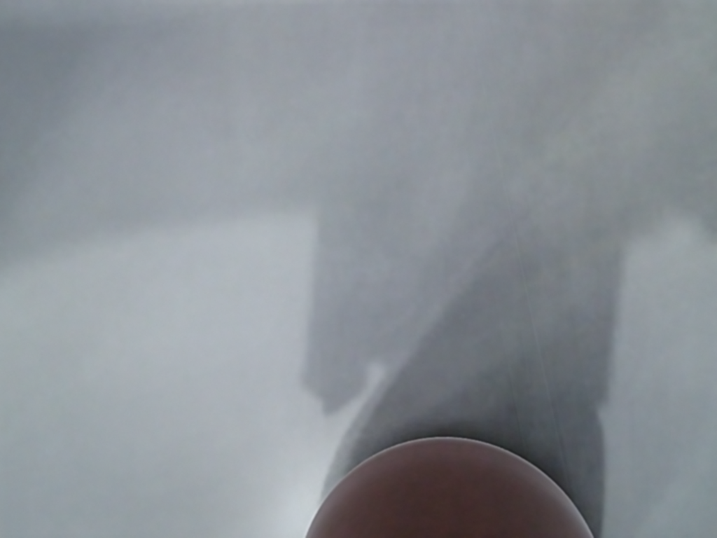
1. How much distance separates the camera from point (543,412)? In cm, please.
That's 23.0 cm.
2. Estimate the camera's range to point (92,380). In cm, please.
About 24.3 cm.
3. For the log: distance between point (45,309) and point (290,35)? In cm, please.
Looks like 12.7 cm.
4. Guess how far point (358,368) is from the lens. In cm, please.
Looks like 23.5 cm.
